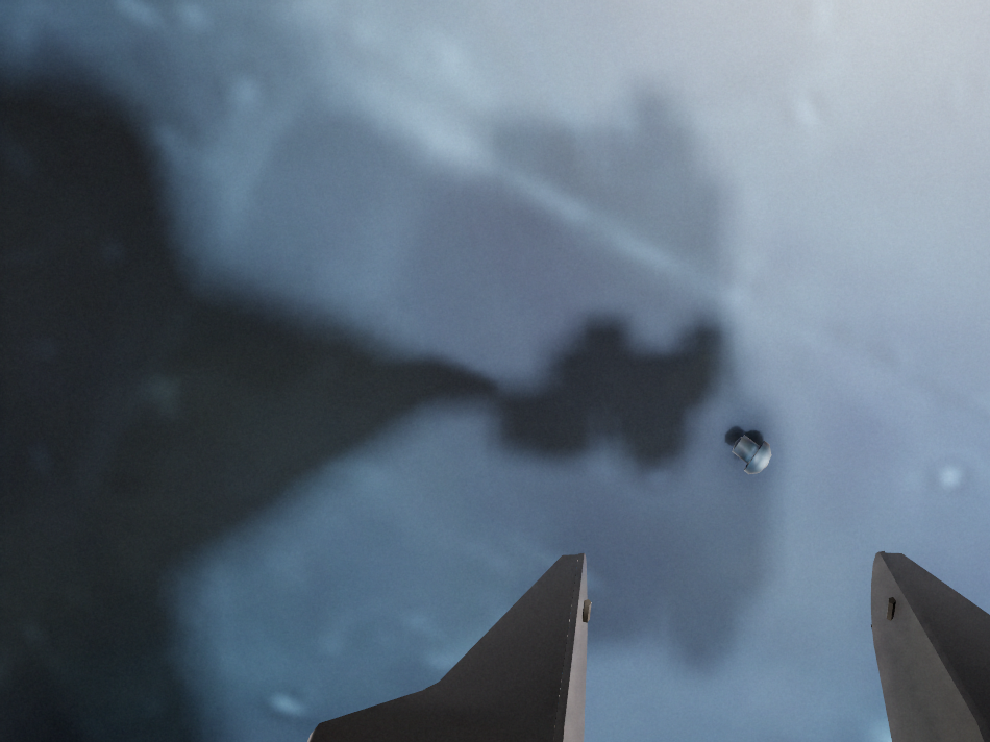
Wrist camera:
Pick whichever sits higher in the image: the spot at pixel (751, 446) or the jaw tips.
the spot at pixel (751, 446)
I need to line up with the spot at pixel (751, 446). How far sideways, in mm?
4 millimetres right
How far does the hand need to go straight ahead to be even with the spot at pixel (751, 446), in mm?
around 52 millimetres
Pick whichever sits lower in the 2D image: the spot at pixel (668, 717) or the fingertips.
the spot at pixel (668, 717)
